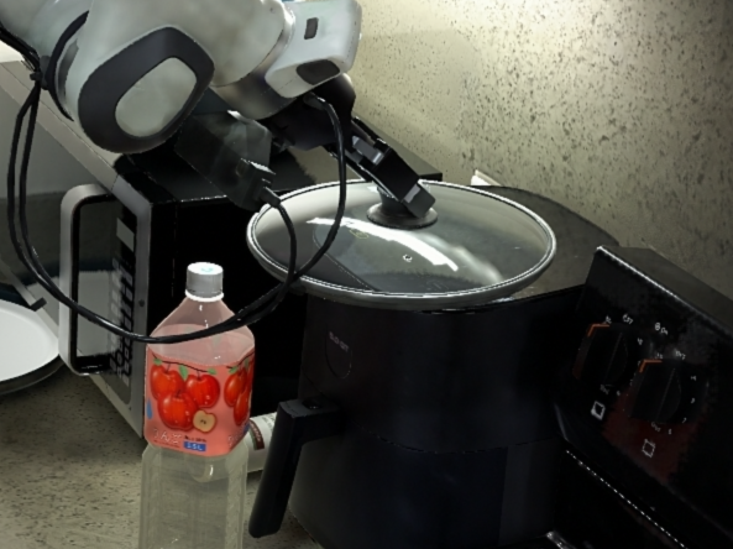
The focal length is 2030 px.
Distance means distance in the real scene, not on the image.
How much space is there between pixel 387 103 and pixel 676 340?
734 millimetres

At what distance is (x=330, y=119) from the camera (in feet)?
5.319

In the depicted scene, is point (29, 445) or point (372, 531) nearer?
point (372, 531)

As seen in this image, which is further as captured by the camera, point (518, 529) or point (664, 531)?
point (518, 529)

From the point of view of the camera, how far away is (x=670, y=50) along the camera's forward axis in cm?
181.0

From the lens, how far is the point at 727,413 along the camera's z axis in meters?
1.592

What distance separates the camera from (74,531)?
1916 mm

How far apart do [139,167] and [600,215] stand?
18.30 inches

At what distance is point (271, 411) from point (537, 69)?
0.445 metres

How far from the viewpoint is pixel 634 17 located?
185.4cm

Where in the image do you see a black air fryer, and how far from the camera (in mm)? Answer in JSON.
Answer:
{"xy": [370, 479], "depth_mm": 1818}

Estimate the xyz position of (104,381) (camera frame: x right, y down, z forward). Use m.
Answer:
(-0.272, 0.111, 2.105)

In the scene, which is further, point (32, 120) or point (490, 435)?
point (490, 435)

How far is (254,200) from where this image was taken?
1575 millimetres

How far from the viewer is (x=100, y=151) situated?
6.805 ft

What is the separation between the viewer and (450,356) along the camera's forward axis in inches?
68.88

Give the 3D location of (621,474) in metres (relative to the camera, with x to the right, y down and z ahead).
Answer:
(0.215, 0.169, 1.715)

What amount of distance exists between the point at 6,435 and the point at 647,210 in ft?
2.296
